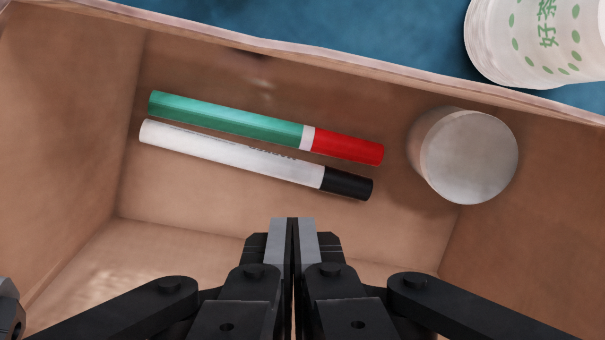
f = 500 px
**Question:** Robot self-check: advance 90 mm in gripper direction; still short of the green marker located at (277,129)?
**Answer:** yes

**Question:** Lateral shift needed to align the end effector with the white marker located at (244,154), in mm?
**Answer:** 29 mm to the left

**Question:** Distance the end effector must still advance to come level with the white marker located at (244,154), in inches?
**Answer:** 6.0 in

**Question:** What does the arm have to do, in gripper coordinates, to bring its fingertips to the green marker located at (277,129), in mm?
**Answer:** 9 mm to the left, then 13 mm up, then 152 mm forward

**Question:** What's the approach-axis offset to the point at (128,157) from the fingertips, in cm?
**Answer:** 16.5 cm

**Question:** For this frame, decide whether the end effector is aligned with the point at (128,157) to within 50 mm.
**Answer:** no

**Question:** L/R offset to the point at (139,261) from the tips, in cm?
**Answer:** 8.3 cm to the left

